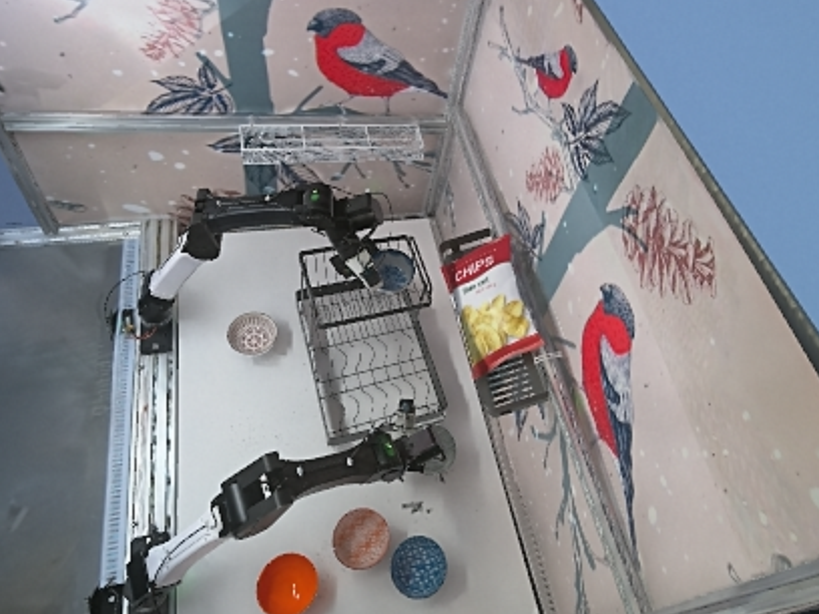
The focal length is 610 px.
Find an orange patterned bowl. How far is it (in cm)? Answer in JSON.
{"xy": [356, 538], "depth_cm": 128.5}
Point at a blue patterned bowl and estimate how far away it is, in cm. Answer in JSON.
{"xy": [410, 562], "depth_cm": 127.8}
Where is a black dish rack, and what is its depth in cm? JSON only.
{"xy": [314, 312], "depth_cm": 129.6}
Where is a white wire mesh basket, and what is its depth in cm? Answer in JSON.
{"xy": [358, 139], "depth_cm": 157.1}
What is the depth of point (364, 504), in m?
1.34
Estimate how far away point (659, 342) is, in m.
0.91
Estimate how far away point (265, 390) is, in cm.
144.6
